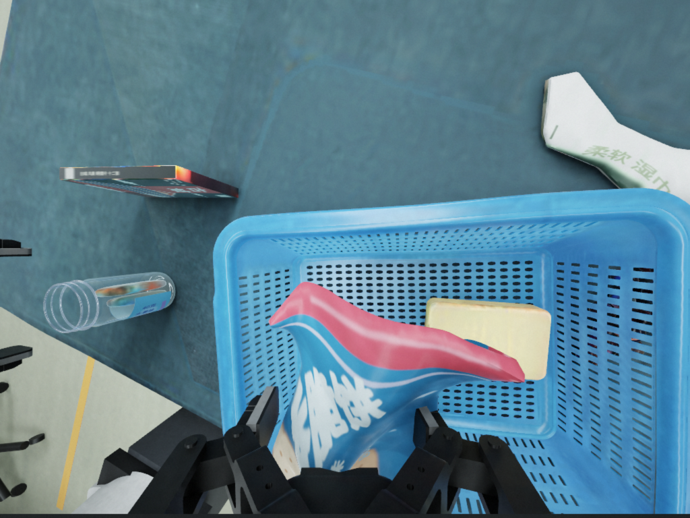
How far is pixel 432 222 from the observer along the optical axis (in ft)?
0.62

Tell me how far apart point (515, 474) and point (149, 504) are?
134 mm

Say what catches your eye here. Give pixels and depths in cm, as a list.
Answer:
- clear jar [110, 299]: 27.3 cm
- blue basket [616, 214]: 16.7 cm
- thin flat box [131, 184]: 27.3 cm

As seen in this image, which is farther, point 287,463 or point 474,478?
point 287,463

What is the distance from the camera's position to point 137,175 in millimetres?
246

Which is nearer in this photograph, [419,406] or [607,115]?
[419,406]

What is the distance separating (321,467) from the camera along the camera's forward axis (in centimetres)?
11.7

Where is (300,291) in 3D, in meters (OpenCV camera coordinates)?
(-0.026, 0.019, 0.151)

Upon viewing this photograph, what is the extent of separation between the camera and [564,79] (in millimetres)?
243

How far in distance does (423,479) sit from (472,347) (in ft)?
0.17

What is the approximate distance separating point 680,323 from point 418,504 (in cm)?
20.6

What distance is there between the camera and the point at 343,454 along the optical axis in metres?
0.12

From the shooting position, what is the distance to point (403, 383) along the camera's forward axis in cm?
11.3

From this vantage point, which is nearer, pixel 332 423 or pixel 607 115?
pixel 332 423

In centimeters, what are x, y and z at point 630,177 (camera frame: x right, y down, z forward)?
(26.1, -7.4, 23.6)

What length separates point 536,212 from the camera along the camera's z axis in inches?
6.90

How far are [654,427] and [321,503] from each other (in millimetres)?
241

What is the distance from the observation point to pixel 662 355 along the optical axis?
6.70 inches
